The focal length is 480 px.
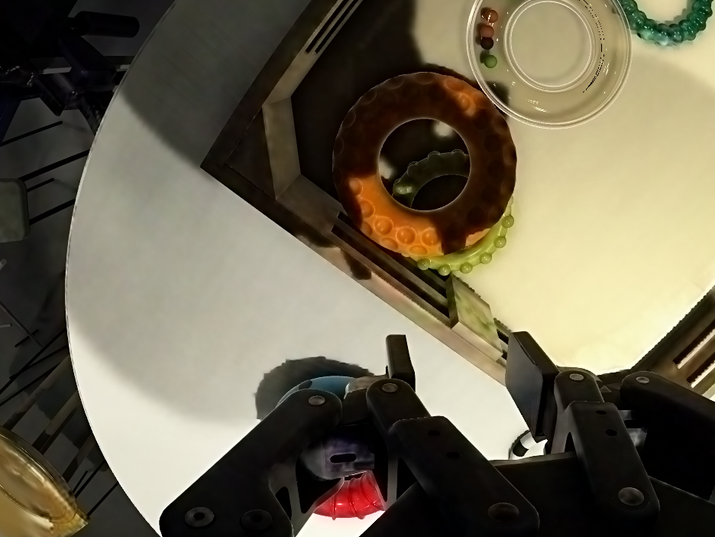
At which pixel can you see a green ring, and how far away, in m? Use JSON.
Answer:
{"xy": [636, 21], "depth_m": 0.190}

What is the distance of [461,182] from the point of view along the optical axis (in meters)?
0.247

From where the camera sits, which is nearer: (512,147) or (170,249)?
(512,147)

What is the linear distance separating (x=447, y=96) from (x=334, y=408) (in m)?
0.151

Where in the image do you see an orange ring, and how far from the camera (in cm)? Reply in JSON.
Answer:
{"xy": [392, 230], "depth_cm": 22.4}

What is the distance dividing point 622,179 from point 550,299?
0.082 m

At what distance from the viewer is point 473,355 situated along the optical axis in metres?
0.230

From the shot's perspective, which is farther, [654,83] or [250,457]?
[654,83]

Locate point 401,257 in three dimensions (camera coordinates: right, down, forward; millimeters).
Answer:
(23, -6, 257)

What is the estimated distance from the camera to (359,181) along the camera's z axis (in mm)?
223

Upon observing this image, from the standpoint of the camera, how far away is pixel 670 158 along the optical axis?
0.226 metres

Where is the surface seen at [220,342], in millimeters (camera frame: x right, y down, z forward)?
(-91, 49, 310)

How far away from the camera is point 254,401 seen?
328 mm

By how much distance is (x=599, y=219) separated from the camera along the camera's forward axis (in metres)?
0.246

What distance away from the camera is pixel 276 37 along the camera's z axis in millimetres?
227

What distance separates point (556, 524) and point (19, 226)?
3.195ft

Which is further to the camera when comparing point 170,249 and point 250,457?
point 170,249

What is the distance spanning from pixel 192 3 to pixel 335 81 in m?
0.091

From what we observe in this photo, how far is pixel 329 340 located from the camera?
299 mm
